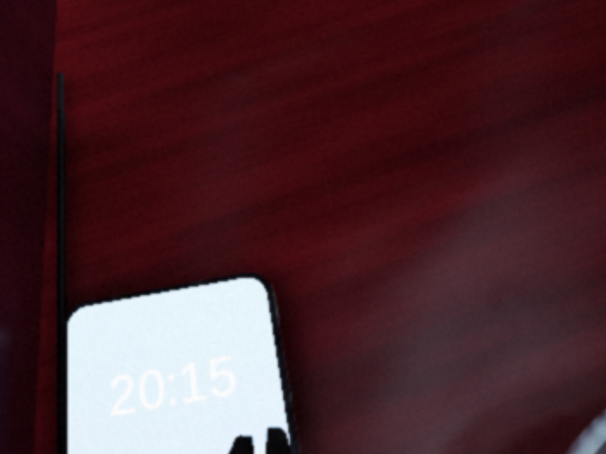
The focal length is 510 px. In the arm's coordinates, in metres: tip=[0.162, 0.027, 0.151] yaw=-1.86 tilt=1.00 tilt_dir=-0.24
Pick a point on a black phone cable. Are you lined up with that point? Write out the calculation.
Black phone cable: pixel (61, 88)
Spot straight below the gripper: (283, 448)
Offset right in the picture ≈ -0.098 m
Offset up in the picture ≈ 0.148 m
Picture right, in the arm's axes = (cos(yaw), sin(yaw)) = (cos(-1.86), sin(-1.86)) = (-0.285, -0.958)
Picture up, in the arm's axes = (-sin(yaw), cos(yaw)) = (0.958, -0.285)
Move = offset right × picture right + offset up × picture up = -0.098 × (-0.285, -0.958) + 0.148 × (0.958, -0.285) = (0.170, 0.052) m
New position = tip + move = (0.162, 0.027) + (0.170, 0.052) = (0.332, 0.079) m
Length of the move = √(0.170² + 0.052²) = 0.178 m
Lined up (within 0.02 m)? 0.178 ≥ 0.02, so no
